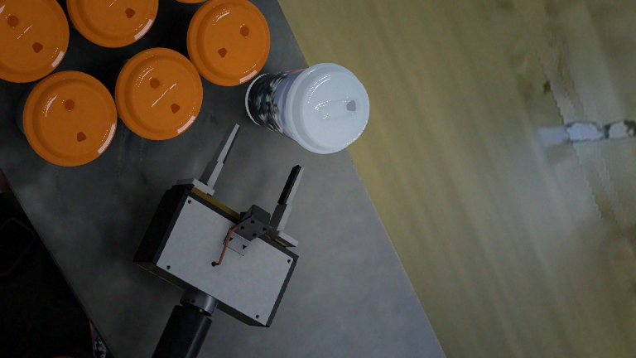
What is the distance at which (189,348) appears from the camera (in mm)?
1171

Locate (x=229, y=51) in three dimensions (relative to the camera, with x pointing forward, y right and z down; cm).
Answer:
(117.1, -8.7, -12.6)

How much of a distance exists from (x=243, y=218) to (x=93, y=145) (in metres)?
0.176

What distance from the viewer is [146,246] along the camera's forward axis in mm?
1179

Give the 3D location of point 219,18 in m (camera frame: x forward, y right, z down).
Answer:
(1.161, -0.097, -0.157)

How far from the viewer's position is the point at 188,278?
1173 millimetres

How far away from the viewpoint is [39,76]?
3.574 feet

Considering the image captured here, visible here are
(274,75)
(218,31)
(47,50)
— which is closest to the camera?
(47,50)

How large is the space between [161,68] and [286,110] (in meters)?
0.131

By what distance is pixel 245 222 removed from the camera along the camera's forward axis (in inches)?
46.78

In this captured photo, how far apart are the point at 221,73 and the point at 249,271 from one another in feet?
0.675

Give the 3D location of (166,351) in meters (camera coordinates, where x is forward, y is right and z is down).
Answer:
(1.167, -0.150, 0.170)

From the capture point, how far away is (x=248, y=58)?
1.182m

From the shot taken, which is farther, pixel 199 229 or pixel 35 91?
pixel 199 229

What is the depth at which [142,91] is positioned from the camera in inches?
44.56

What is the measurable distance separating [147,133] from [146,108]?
0.026 m

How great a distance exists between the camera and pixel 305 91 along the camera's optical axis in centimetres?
116.6

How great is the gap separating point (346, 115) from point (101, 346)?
1.789 ft

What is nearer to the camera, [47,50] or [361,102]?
[47,50]

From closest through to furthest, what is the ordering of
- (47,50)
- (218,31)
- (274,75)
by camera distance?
(47,50), (218,31), (274,75)

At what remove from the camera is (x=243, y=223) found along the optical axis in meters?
1.190

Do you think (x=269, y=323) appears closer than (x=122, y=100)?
No
